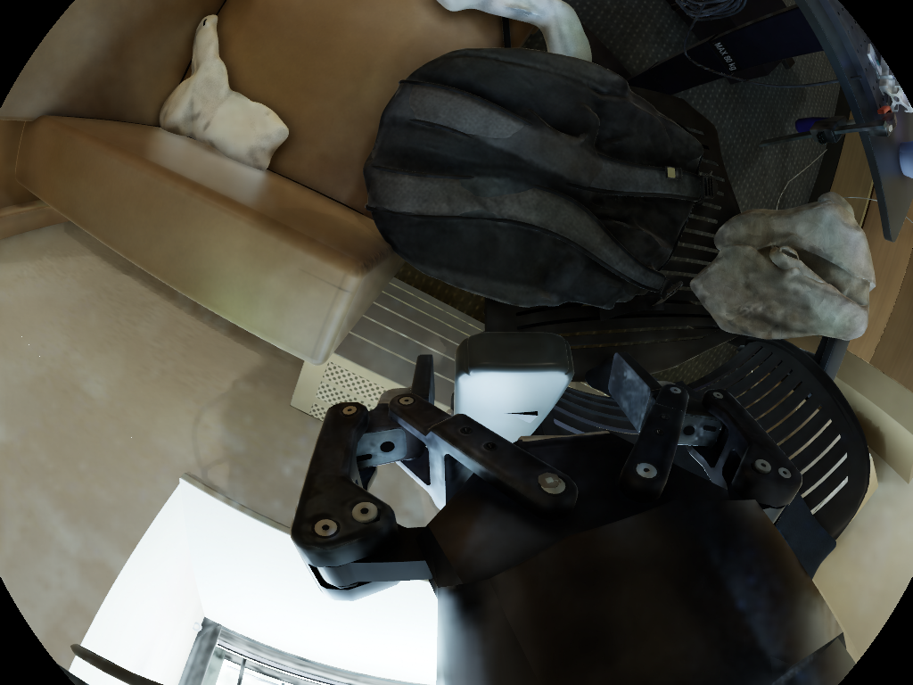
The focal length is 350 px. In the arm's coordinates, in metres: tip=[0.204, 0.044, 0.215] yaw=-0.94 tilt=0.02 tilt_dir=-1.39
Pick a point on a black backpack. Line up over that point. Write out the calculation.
Black backpack: at (498, 196)
Where the gripper would land: (477, 264)
Error right in the image ≈ 0.026 m
Error up in the image ≈ 0.081 m
Image right, in the arm's axes = (cos(yaw), sin(yaw)) = (cos(-0.94), sin(-0.94)) = (0.590, -0.808)
Image up, in the arm's axes = (-sin(yaw), cos(yaw)) = (0.808, 0.590)
Move = error right × image right + error up × image up = 0.026 × (0.590, -0.808) + 0.081 × (0.808, 0.590) = (0.081, 0.027) m
Target = tip + move = (0.204, 0.044) + (0.081, 0.027) = (0.285, 0.071) m
Distance to move = √(0.081² + 0.027²) = 0.085 m
Lined up to begin with (within 0.02 m)? 0.085 ≥ 0.02, so no
